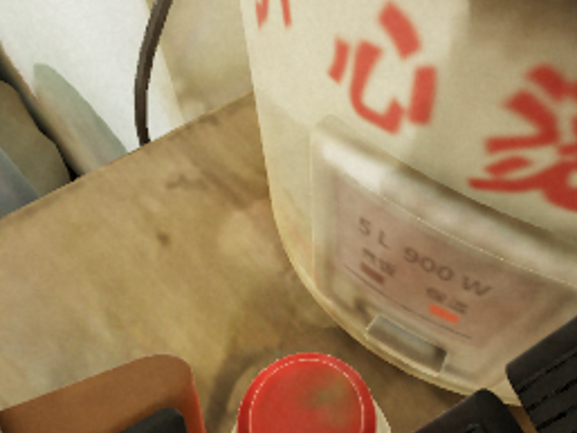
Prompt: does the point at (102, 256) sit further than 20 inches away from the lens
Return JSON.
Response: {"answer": false}

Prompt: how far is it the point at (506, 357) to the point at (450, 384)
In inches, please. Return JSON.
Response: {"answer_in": 2.3}

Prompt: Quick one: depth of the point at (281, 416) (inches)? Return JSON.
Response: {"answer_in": 3.6}

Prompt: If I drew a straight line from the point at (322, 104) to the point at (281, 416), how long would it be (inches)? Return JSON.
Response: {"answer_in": 2.9}

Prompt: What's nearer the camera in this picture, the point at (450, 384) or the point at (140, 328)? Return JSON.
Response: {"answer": "point at (450, 384)"}

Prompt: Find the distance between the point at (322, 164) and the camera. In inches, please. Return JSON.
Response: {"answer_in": 4.7}

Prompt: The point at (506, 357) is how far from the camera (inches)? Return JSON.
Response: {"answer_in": 5.0}

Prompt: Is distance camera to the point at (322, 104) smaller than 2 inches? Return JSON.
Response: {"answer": false}

